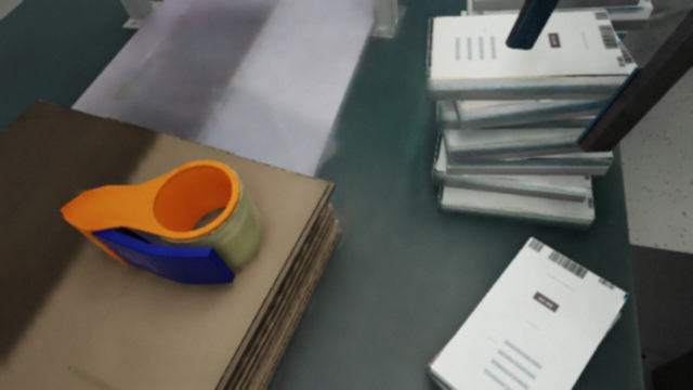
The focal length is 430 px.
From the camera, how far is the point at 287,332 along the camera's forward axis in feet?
1.332

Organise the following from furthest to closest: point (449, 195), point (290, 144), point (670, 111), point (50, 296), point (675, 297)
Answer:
point (670, 111), point (675, 297), point (290, 144), point (449, 195), point (50, 296)

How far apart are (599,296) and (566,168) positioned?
0.127 m

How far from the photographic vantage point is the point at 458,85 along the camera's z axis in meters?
0.357

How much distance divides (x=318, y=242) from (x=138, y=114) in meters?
0.401

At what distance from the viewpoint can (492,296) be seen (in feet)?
1.214

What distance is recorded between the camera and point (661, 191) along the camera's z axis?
1147mm

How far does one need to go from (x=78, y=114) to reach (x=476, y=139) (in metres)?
0.439

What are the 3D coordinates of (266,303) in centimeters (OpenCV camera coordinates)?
(-6.1, 8.4, 33.1)

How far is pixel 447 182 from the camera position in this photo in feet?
1.523

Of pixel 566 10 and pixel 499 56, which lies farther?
pixel 566 10

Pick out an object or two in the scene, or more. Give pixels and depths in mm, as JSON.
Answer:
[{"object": "brown layered slab", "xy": [279, 308], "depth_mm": 382}]

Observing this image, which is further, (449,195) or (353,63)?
(353,63)

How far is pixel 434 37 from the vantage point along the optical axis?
0.387 meters

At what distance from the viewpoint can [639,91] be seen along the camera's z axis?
0.216m

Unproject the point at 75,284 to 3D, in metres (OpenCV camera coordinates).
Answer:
(-0.227, 0.075, 0.359)

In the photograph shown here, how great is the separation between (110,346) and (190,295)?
6.6cm

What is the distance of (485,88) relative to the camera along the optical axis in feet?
1.168
